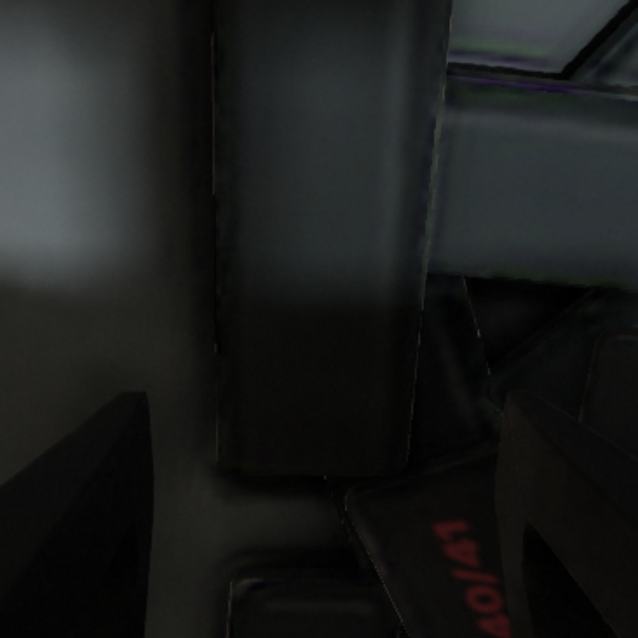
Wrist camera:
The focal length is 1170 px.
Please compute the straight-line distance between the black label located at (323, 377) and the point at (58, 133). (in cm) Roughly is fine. 4 cm
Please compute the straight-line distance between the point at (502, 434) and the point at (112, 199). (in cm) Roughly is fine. 5 cm
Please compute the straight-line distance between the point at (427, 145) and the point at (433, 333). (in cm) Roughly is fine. 3 cm
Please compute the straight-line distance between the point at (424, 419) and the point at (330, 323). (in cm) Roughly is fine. 2 cm
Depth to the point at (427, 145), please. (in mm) 121 mm
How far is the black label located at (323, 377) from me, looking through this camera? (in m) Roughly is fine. 0.14 m
